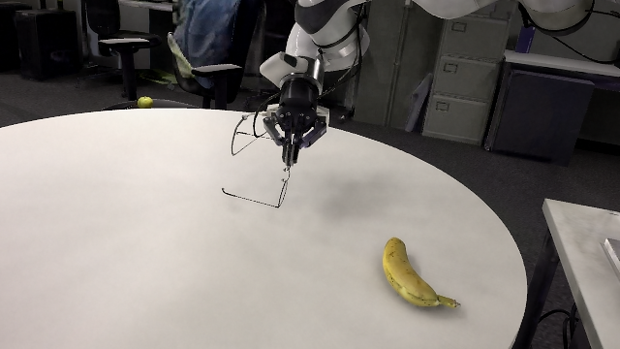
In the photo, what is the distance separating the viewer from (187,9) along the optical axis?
7.489ft

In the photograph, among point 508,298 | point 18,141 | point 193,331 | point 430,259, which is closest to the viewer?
point 193,331

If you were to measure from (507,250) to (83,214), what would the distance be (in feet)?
2.485

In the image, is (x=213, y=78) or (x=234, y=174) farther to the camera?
(x=213, y=78)

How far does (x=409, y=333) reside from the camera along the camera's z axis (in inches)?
26.45

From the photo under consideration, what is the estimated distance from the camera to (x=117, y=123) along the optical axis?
1.319 metres

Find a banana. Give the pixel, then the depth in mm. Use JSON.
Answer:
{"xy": [395, 257], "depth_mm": 779}

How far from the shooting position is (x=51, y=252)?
0.753 m

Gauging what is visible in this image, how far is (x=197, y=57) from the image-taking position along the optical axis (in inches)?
90.06

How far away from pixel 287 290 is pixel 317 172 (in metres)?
0.468

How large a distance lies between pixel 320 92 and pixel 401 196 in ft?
0.942

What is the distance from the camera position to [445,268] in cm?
83.6

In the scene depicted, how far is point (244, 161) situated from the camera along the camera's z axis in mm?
1173

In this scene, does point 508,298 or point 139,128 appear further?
point 139,128

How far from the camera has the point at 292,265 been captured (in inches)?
31.24

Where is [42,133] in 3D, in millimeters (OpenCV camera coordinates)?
(-641, -99, 1196)

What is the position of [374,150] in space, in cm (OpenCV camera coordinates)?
(17.3, -6.4, 134.5)

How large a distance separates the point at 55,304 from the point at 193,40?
1.831 m
